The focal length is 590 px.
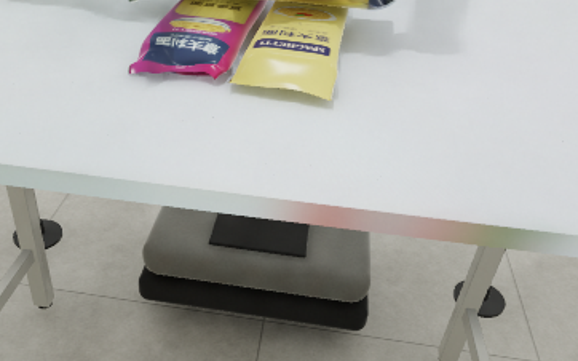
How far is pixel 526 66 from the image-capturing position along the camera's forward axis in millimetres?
656

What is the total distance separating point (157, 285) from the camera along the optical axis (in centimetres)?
120.2

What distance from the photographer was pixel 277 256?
117.4cm

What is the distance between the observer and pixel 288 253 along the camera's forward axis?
1.176 meters

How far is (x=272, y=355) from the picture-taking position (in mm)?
1215

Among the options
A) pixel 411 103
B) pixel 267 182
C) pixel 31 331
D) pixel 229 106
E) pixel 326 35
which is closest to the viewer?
pixel 267 182

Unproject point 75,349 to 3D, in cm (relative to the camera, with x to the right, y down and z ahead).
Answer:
(-44.2, 34.9, 117.1)

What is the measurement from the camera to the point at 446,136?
50.6cm

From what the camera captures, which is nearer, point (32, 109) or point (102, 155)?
point (102, 155)

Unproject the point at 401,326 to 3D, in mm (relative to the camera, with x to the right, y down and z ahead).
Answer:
(252, 330, 1325)

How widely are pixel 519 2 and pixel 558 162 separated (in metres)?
0.446

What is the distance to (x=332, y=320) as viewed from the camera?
3.941ft

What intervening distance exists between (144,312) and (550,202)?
1.020 meters

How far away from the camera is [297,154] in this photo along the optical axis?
45.9 centimetres

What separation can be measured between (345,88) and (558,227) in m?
0.235

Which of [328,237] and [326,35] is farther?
[328,237]

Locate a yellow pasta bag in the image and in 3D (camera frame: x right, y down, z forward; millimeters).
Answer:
(308, 56), at (17, -111, 546)

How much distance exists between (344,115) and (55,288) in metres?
1.027
